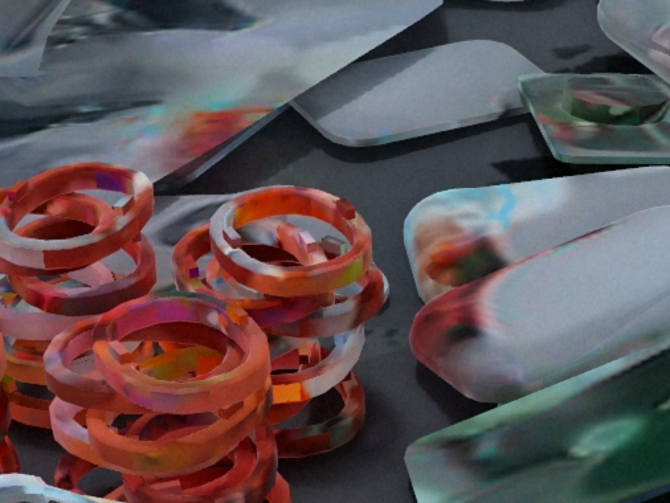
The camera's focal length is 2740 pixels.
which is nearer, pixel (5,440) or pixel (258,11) pixel (5,440)
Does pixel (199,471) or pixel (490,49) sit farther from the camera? pixel (490,49)
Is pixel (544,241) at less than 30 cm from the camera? no
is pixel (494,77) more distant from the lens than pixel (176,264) yes
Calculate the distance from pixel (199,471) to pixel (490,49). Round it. 15 cm
